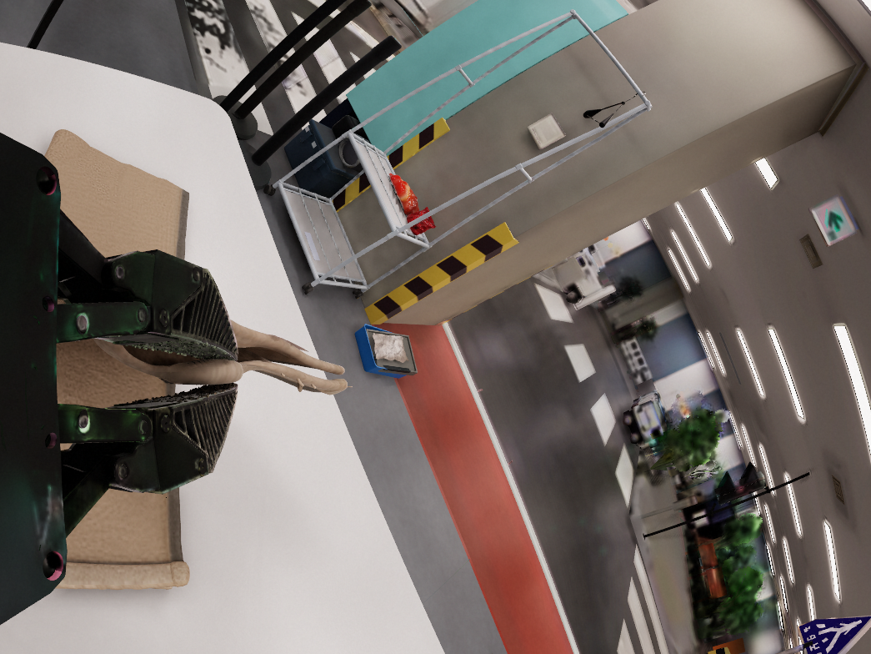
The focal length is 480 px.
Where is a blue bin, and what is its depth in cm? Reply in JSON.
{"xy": [380, 346], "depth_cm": 213.7}
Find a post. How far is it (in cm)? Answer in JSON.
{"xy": [331, 94], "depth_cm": 173.8}
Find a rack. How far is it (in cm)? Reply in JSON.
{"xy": [318, 243], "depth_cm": 206.5}
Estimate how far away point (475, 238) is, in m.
2.004
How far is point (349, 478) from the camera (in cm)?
51.6
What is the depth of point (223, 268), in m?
0.483
